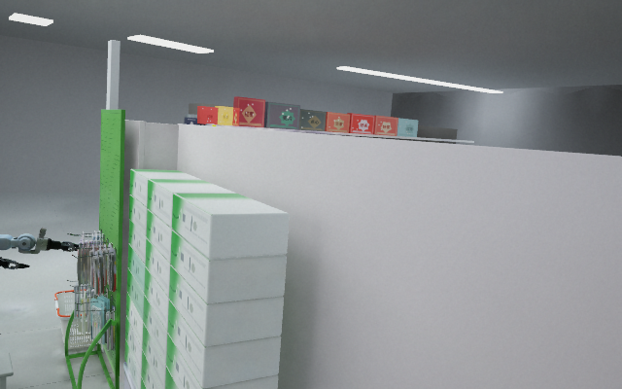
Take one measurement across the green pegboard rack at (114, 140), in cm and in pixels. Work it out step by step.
Actual span ≈ 70.0 cm
Edges: (109, 242), (111, 112)
Span in pixels = √((111 − 109)² + (242 − 112)²) = 130 px
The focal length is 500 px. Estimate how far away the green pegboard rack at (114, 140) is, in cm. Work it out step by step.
Distance from the camera = focal length × actual span ÷ span in pixels = 500 × 70.0 ÷ 130 = 269.2 cm
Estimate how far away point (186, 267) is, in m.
1.54
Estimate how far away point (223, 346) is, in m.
1.40
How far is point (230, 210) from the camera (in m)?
1.41
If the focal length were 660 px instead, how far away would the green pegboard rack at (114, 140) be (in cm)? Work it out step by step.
Distance from the camera = focal length × actual span ÷ span in pixels = 660 × 70.0 ÷ 130 = 355.4 cm
